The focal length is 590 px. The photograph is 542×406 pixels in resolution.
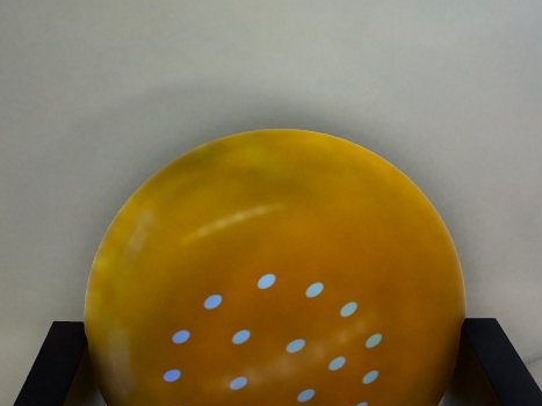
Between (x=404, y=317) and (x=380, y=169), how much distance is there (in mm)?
25

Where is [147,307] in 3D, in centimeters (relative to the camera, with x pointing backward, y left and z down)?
(-9.6, 2.0, 1.7)

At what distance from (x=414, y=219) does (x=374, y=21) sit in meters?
0.04

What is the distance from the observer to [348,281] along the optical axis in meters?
0.10

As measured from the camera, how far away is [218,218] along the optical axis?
3.71 inches

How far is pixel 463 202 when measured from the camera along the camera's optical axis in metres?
0.13

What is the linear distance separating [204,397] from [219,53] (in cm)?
6.5

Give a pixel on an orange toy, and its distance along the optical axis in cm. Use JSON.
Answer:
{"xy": [361, 266], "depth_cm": 9.6}

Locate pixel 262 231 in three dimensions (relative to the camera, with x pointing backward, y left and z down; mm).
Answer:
(-94, 1, 5)

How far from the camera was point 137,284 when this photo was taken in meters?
0.10

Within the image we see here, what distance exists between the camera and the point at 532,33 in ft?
0.39

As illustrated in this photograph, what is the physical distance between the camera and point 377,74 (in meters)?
0.12

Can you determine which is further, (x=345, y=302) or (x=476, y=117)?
(x=476, y=117)

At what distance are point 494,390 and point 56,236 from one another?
91 mm

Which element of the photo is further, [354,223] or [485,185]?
[485,185]

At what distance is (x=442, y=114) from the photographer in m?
0.12

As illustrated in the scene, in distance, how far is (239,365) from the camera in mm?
96
